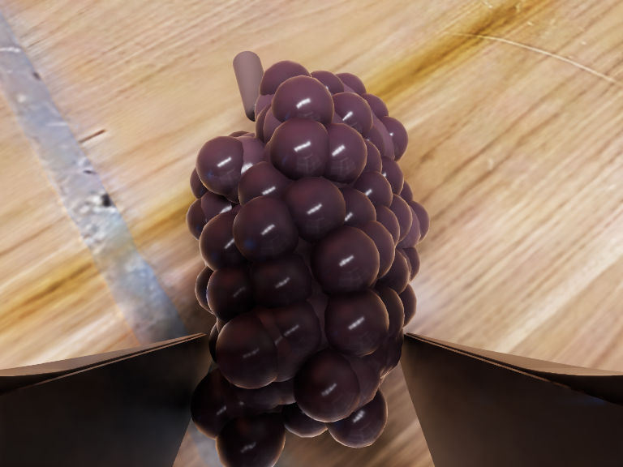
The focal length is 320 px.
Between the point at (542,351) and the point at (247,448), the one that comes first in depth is the point at (247,448).
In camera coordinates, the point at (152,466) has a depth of eight centimetres.
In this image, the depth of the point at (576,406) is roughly four centimetres.
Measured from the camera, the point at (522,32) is seventeen centimetres away.
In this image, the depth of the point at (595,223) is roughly fifteen centimetres.
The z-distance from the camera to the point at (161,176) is fifteen centimetres.
